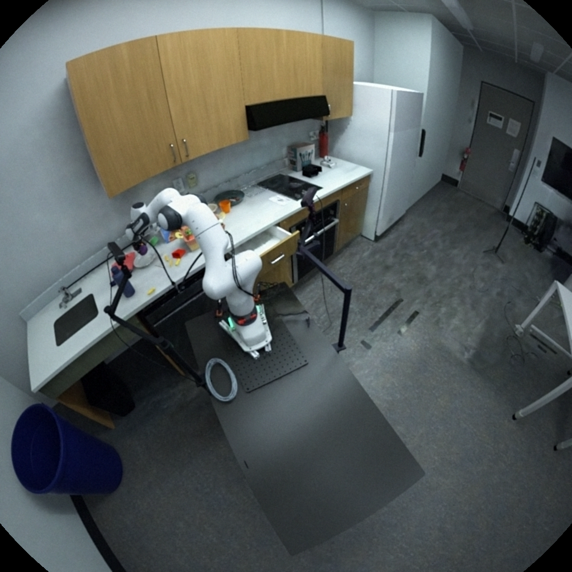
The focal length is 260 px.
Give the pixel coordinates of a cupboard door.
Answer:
(347, 224)

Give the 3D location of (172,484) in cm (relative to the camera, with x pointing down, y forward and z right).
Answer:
(134.4, 125.3, -77.2)

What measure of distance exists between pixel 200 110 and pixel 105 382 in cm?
210.5

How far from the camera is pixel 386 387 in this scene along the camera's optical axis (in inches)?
66.56

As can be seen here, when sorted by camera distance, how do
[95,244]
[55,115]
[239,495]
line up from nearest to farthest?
[55,115] → [239,495] → [95,244]

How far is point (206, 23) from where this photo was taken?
99.5 cm

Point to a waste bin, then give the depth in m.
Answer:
(110, 400), 1.368 m

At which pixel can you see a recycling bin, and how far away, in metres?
(66, 452), 0.805 metres

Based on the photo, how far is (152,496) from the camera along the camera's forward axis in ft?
3.836

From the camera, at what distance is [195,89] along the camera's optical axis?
1025 millimetres

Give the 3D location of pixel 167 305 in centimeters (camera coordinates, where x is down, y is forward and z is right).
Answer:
(10.7, 131.7, -66.0)

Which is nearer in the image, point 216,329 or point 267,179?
point 216,329

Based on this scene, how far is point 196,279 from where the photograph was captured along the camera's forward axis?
140.8cm

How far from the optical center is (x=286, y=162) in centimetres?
224.4

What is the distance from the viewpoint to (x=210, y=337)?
121.4cm

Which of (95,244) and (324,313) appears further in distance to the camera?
(324,313)

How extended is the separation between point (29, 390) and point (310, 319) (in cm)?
246.4

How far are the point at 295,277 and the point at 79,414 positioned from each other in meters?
2.331

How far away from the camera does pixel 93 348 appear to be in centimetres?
109.0

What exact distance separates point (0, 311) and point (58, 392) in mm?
760
